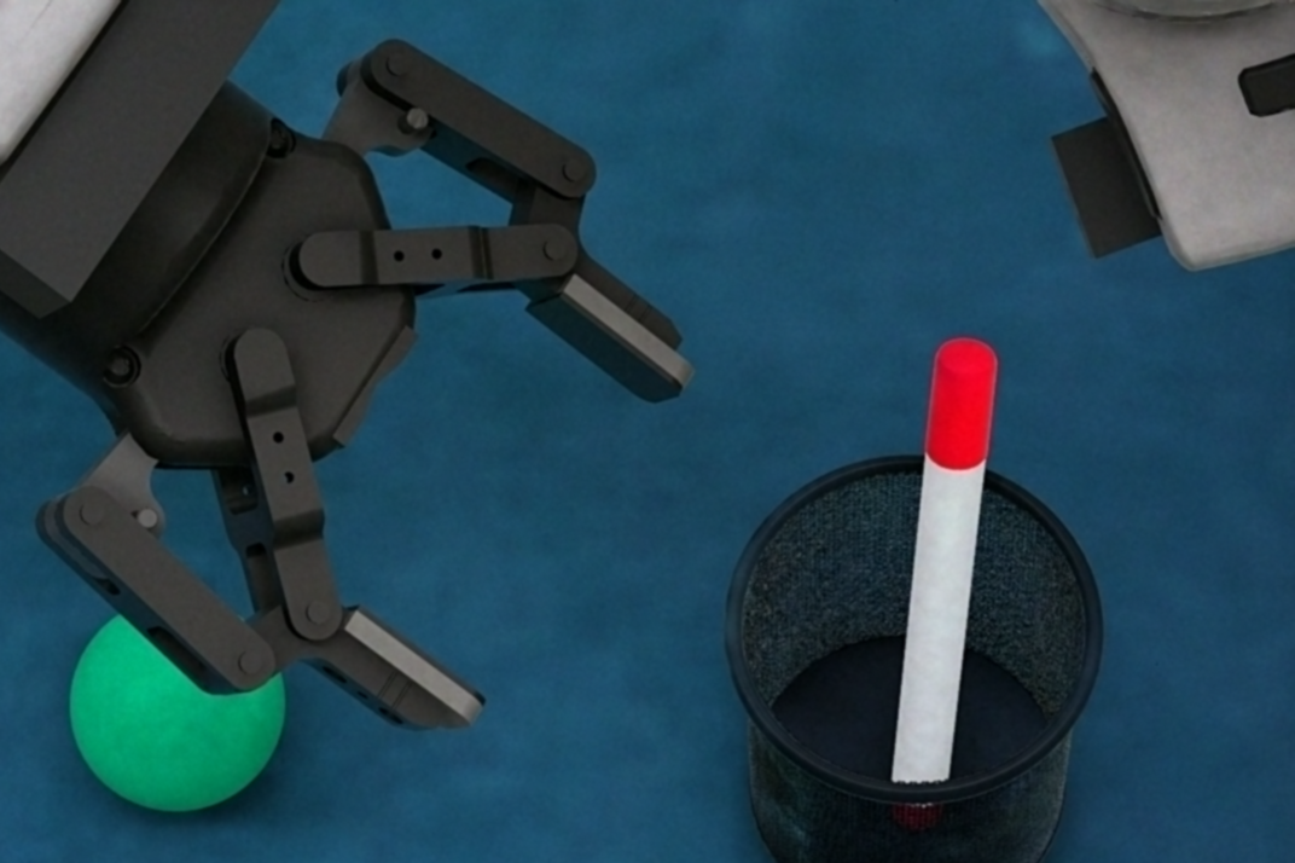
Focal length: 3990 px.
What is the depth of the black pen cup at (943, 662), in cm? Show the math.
Actual size ≈ 8.7 cm
Opposite edges: (727, 662), (1101, 662)
Size in the image = 1101 − 727 = 374 px
Depth = focal length × actual size / size in the image = 3990 × 8.7 / 374 = 92.8 cm
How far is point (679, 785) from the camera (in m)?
1.029
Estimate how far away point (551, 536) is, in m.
1.064
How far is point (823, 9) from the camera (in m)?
1.133
